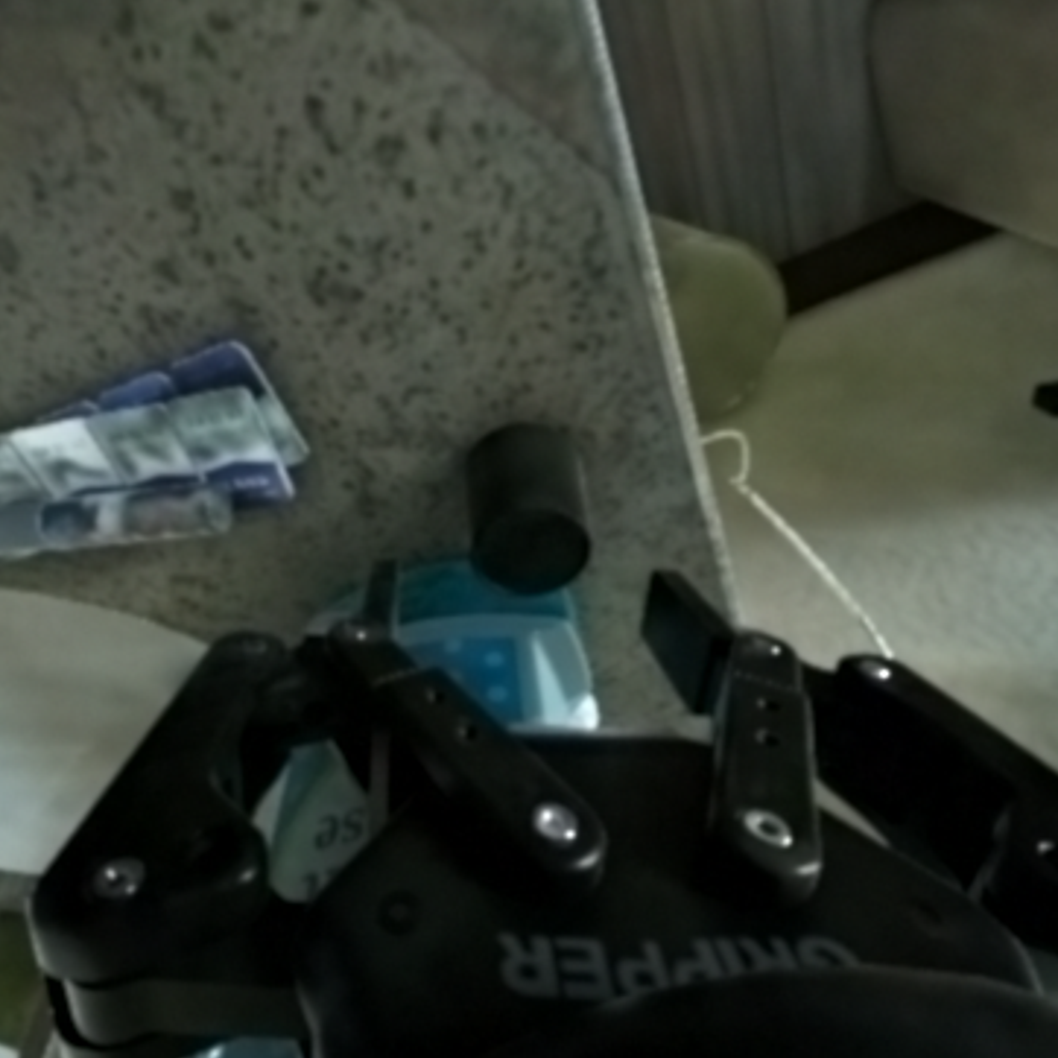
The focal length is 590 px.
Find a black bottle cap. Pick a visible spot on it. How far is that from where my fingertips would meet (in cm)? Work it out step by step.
Where the fingertips would meet: at (522, 585), depth ≈ 17.0 cm
Black bottle cap: at (504, 483), depth ≈ 18.5 cm
Ahead = object depth − fingertip depth = 18.5 − 17.0 = 1.5 cm
Right of the fingertips ≈ -0.3 cm
Down from the fingertips ≈ -3.0 cm
Distance = √(ahead² + right² + down²) = √(1.5² + (-0.3)² + (-3.0)²) = 3.4 cm
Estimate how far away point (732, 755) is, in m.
0.082
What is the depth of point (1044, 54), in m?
0.594
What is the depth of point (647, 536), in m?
0.238
